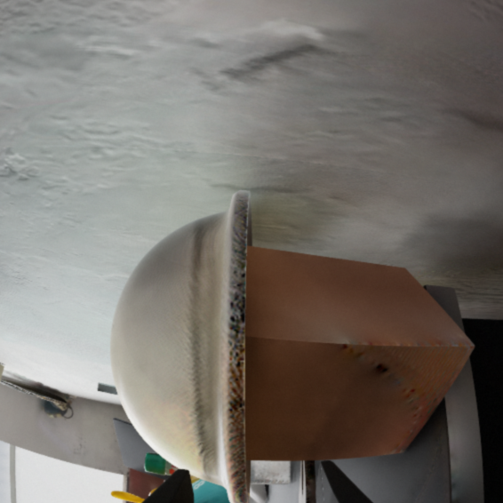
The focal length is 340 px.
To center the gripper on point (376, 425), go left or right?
Relative to the end effector, point (376, 425) falls on the right.
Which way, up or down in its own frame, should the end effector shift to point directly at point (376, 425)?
In gripper coordinates, pointing straight at point (376, 425) requires the gripper to move down.
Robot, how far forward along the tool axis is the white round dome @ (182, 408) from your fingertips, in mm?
Only counting the approach direction, the white round dome @ (182, 408) is forward of the fingertip plane by 18 millimetres.
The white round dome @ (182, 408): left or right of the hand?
For alignment with the white round dome @ (182, 408), the direction of travel is left.
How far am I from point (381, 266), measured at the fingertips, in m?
Distance from the claw tips to point (381, 266) is estimated at 0.118 metres.
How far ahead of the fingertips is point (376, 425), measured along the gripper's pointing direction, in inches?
In the pointing direction, the distance still to close between the jaws and point (376, 425) is 1.6 inches.
